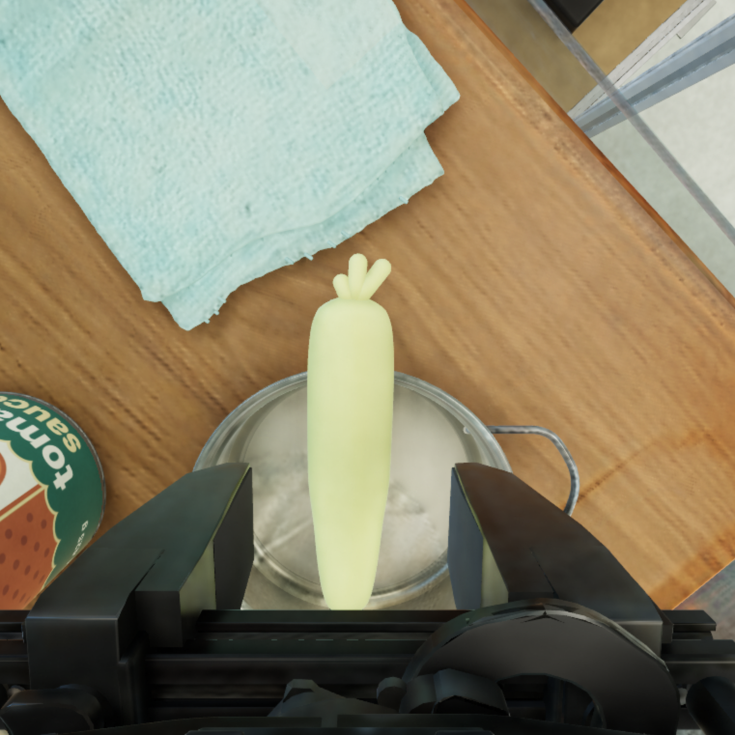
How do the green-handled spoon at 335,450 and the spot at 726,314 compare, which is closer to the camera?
green-handled spoon at 335,450
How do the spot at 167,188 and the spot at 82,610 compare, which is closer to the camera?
spot at 82,610
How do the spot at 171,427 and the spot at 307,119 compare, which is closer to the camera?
spot at 307,119
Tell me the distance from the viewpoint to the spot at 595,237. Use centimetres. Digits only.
17.3
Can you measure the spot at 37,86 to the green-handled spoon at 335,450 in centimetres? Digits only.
13.5
